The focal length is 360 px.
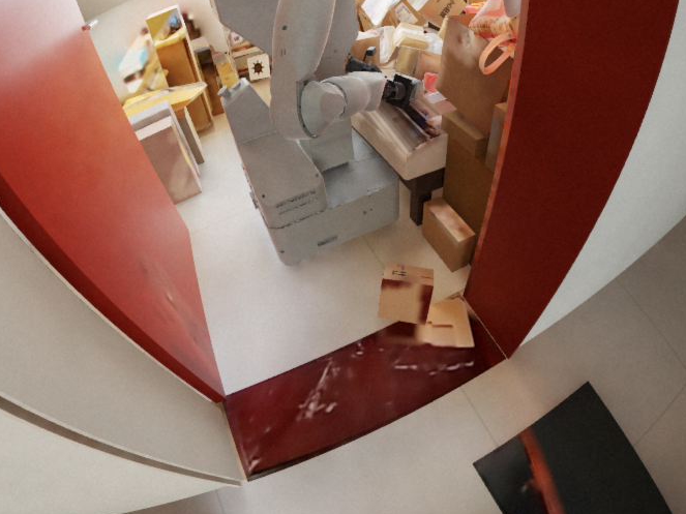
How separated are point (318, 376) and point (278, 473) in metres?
0.323

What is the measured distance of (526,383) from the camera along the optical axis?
971 mm

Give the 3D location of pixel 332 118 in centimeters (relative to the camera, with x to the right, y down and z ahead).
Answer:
(-2.0, -26.5, 65.4)

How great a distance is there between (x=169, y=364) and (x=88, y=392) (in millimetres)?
365

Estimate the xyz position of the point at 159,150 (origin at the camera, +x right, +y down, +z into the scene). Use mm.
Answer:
(-834, -488, 1452)

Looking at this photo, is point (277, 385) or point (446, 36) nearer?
point (446, 36)

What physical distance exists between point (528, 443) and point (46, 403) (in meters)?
1.112

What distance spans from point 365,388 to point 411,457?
0.252 meters

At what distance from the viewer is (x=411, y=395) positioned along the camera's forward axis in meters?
1.001

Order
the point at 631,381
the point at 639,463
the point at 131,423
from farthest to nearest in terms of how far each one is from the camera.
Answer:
the point at 631,381 → the point at 639,463 → the point at 131,423

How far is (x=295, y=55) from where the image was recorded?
1.869ft

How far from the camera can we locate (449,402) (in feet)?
3.197

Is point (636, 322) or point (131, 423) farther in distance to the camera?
point (636, 322)

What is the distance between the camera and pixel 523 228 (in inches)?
29.66

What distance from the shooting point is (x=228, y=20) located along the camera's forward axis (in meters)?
0.760

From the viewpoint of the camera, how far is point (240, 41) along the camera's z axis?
222.8 centimetres

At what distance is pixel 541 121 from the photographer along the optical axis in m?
0.569
